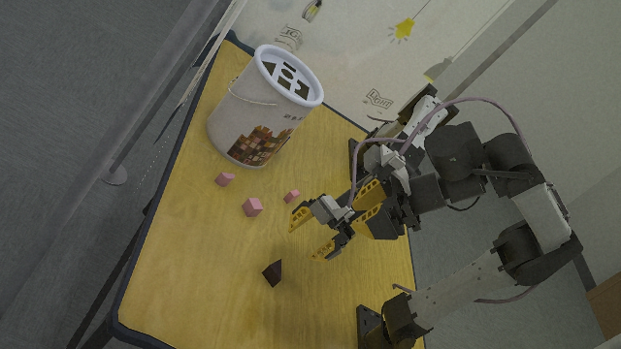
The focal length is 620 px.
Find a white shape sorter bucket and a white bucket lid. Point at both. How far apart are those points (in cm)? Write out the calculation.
White shape sorter bucket: pixel (241, 123), depth ≈ 131.9 cm
White bucket lid: pixel (277, 58), depth ≈ 137.2 cm
Gap in the image plane ≈ 16.6 cm
Depth gap = 137.2 - 131.9 = 5.3 cm
Straight-line distance = sqrt(gap in the image plane^2 + depth gap^2) = sqrt(16.6^2 + 5.3^2) = 17.4 cm
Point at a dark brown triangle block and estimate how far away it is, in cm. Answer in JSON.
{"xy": [271, 275], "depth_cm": 118.5}
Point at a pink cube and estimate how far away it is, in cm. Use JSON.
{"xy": [254, 205], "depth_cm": 127.5}
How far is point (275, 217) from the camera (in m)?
1.340
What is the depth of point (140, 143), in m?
2.377
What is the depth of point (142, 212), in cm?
215.0
